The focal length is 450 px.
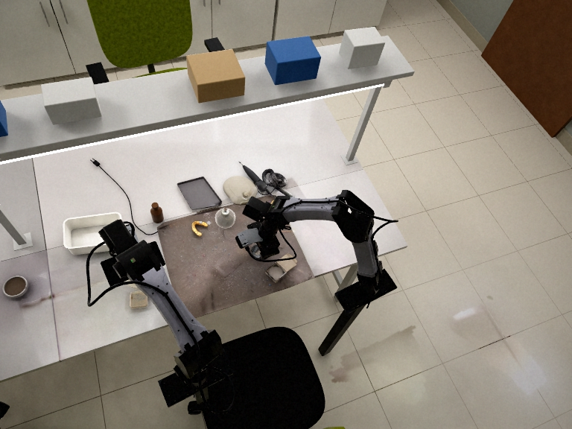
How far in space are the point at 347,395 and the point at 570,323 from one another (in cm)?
133.4

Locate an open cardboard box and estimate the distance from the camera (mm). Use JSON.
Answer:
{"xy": [288, 264], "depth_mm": 1558}

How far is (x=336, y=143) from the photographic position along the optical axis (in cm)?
189.6

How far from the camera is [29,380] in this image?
1986 mm

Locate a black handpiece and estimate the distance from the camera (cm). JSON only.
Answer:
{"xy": [277, 184], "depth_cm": 172.8}

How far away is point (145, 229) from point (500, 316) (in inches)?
75.53

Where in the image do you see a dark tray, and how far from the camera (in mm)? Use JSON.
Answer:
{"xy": [193, 196], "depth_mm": 1669}

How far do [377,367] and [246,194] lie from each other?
1152 mm

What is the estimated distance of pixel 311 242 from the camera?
1631mm

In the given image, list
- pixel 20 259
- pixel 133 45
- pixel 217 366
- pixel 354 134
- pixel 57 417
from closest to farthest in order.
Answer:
pixel 217 366 < pixel 20 259 < pixel 354 134 < pixel 57 417 < pixel 133 45

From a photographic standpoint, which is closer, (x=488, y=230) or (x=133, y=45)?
(x=133, y=45)

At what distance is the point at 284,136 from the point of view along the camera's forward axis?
188.1cm

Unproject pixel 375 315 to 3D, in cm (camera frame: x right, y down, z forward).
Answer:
(46.8, 52.7, 233.8)

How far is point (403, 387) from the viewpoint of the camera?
7.091 ft

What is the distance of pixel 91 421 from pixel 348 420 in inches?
44.44

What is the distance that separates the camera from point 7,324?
1357 millimetres

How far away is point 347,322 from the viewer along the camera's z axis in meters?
1.739

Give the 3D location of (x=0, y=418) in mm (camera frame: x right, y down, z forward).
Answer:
(-1173, 837, 1840)

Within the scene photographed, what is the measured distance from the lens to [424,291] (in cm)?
244.3

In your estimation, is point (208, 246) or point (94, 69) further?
point (94, 69)
